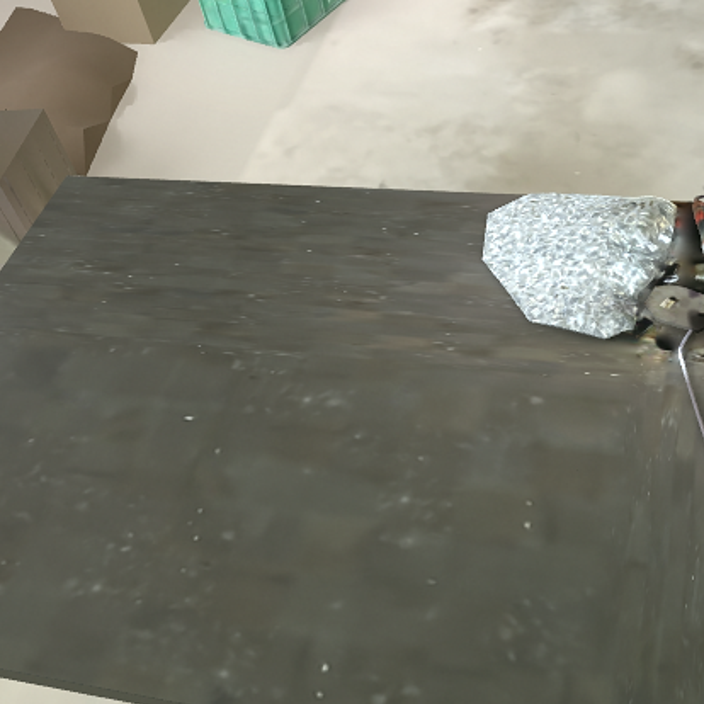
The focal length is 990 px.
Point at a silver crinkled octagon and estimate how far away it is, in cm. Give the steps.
Location: (594, 237)
Edges: (484, 262), (659, 268)
Apparent span = √((659 - 484)² + (268 - 262)²) = 175 px
True span ≈ 26.4 cm
Depth = focal length · true span / apparent span = 990 · 26.4 / 175 = 149.3 cm
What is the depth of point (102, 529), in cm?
132.1
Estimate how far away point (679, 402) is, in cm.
132.3
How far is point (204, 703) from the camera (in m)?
1.141
